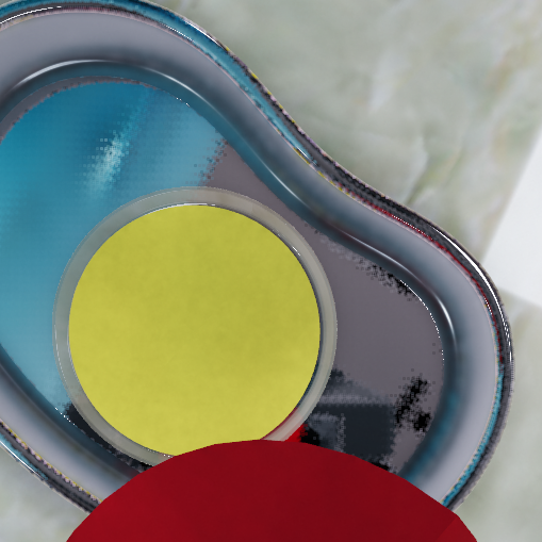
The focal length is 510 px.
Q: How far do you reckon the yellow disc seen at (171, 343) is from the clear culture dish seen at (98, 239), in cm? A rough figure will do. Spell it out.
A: four centimetres
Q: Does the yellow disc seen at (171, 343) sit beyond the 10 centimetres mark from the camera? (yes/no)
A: yes
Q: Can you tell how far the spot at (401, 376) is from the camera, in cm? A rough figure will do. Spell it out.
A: seventeen centimetres
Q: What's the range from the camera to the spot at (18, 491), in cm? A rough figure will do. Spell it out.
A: fifteen centimetres
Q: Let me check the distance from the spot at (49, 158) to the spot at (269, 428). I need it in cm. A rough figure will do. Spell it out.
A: eleven centimetres
